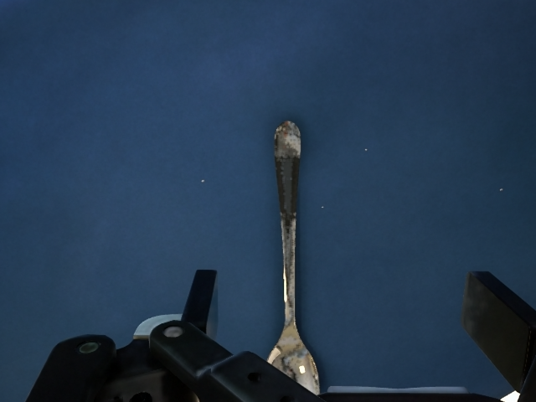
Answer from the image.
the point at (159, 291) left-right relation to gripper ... left
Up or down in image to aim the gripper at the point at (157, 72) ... up
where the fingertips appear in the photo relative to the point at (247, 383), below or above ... above
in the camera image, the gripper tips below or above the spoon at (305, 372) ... above
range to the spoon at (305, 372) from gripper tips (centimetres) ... 11.4
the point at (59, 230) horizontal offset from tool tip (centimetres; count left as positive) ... 13.2
